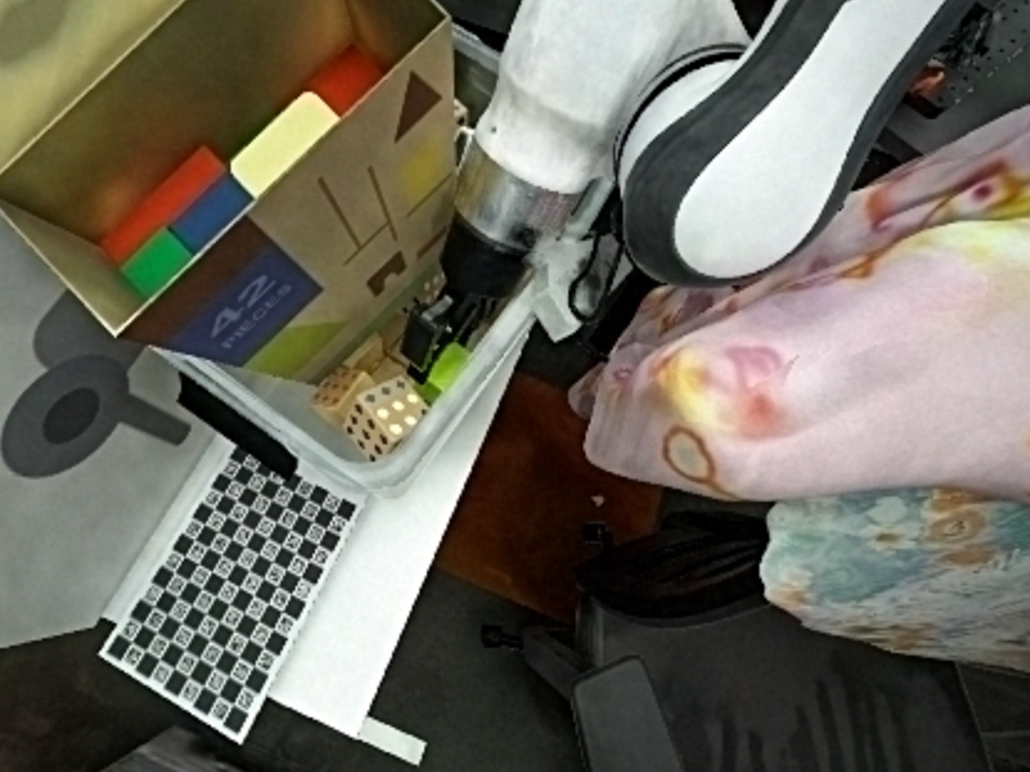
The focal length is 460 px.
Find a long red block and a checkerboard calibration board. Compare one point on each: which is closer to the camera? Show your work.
Long red block: pixel (197, 167), depth ≈ 27.9 cm
Checkerboard calibration board: pixel (251, 532), depth ≈ 55.0 cm
Depths: 27.9 < 55.0
Closer: long red block
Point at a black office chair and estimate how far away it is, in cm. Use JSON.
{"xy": [683, 683], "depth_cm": 63.4}
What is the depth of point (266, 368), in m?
0.369
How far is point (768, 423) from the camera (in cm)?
21.0
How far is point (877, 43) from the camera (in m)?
0.174
